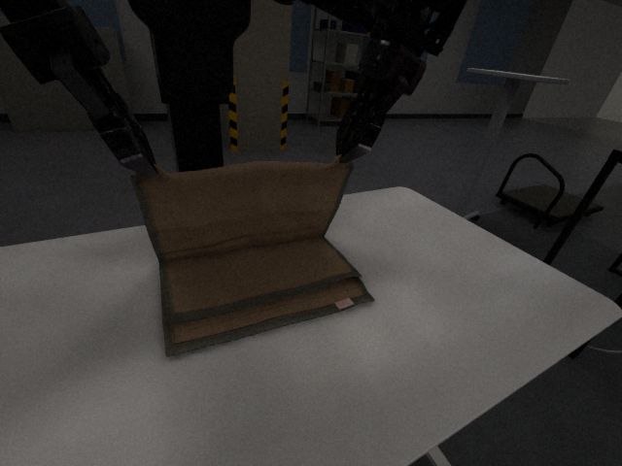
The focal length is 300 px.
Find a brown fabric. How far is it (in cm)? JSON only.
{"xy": [275, 260], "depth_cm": 57.7}
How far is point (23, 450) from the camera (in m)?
0.296
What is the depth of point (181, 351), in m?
0.394
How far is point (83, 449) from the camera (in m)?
0.300
